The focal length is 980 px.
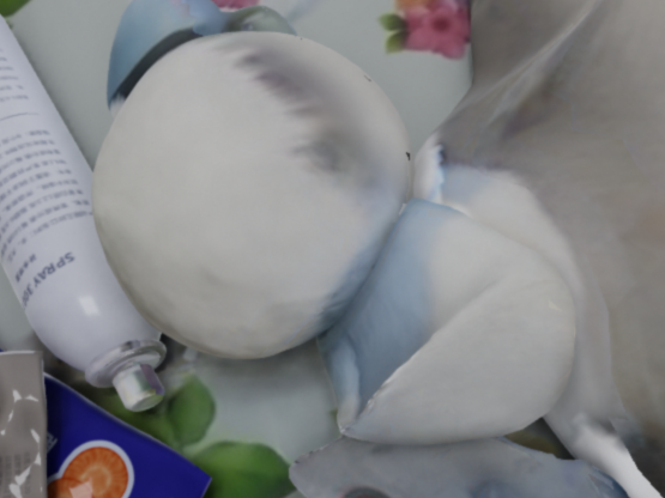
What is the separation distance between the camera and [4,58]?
1.455ft

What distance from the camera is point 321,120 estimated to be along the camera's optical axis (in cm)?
34.4

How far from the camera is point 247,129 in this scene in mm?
339

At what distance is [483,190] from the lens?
338mm

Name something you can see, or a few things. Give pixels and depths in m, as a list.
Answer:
- white spray can (56, 237): 0.392 m

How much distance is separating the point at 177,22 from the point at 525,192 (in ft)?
0.516

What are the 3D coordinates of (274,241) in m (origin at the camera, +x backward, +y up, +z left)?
(-0.332, 0.003, 0.019)

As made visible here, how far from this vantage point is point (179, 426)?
41.0 cm

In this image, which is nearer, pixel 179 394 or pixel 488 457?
pixel 488 457

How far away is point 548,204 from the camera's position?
328 millimetres

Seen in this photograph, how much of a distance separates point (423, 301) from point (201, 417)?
12.8cm

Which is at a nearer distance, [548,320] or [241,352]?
[548,320]

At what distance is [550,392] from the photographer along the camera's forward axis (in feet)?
1.046

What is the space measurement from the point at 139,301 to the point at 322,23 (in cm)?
19.0

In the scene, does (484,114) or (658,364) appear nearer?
(658,364)

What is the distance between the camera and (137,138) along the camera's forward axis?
35.2 centimetres

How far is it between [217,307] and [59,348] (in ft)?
0.283

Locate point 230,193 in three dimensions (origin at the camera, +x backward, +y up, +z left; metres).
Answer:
(-0.332, 0.019, 0.035)
